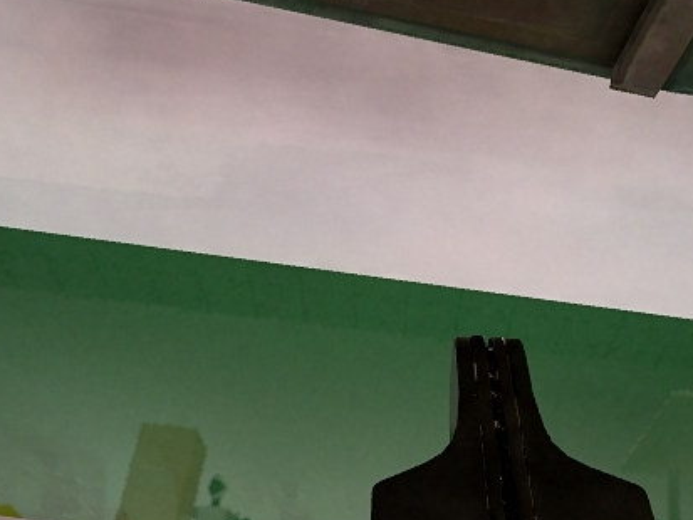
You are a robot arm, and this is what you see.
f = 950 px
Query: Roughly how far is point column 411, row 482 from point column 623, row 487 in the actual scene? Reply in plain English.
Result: I get 0.025 metres.
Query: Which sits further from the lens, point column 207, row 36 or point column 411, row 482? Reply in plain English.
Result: Farther: point column 207, row 36
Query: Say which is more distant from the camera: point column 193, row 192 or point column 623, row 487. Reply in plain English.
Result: Point column 193, row 192, it's more distant.
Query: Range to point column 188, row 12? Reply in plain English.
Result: Estimated at 0.569 metres.
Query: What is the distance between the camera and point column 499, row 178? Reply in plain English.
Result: 0.654 metres or so.
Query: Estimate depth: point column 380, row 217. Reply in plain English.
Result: Roughly 0.721 metres.
